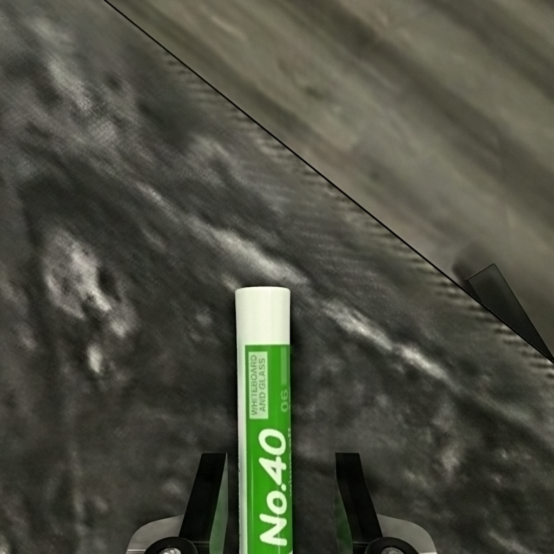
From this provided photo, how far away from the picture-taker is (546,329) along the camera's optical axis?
45.73 inches

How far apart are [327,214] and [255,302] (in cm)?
4.5

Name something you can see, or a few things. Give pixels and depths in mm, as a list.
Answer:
- green pen (255,331): 164 mm

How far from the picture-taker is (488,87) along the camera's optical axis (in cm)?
123.8

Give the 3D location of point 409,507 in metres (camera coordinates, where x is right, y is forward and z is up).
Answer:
(0.044, 0.174, -0.077)

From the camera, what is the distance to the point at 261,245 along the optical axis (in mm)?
186

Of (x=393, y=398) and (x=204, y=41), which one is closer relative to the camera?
(x=393, y=398)

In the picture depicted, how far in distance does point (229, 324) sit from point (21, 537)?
97 mm

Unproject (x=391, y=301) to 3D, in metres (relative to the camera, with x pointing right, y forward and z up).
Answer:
(0.040, 0.184, -0.009)

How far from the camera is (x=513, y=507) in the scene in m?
0.175

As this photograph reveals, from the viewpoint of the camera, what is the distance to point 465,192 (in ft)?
3.943

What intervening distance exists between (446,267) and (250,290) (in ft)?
3.557

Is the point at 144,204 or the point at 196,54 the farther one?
the point at 196,54

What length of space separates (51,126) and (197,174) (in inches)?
2.22

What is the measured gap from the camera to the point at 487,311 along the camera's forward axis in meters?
0.184

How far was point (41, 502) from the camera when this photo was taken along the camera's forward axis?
0.173 metres

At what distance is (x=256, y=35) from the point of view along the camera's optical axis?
1.247 metres

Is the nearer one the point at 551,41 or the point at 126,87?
the point at 126,87
